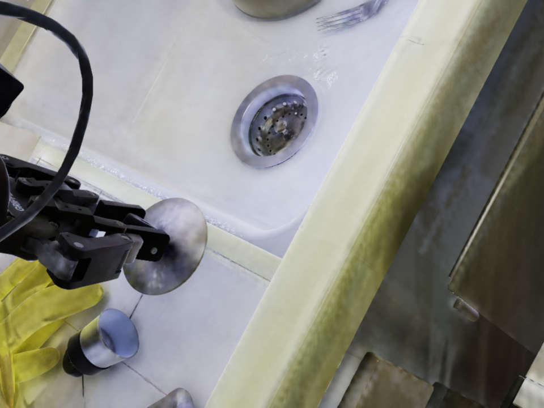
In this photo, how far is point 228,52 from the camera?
3.139 ft

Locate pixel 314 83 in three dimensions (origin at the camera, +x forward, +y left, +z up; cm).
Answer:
(86.9, -4.7, 13.2)

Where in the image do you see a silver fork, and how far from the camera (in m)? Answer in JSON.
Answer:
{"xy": [365, 11], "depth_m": 0.858}

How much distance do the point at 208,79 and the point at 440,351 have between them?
0.442 metres

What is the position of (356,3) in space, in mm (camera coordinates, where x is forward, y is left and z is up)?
(874, -92, 220)

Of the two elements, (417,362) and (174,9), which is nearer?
(417,362)

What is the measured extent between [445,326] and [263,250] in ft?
0.634

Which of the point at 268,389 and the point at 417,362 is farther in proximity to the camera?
the point at 417,362

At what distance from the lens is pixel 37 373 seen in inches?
25.22

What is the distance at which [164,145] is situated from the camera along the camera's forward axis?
957 mm

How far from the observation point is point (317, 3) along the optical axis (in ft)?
2.973

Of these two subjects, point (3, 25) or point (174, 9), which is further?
point (174, 9)

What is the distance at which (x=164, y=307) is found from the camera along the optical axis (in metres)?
0.616

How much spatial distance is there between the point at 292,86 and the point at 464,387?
0.364 m

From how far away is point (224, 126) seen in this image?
3.011 ft

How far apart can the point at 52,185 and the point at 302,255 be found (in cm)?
21.8

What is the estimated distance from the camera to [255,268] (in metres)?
0.582

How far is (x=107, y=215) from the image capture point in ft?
1.803
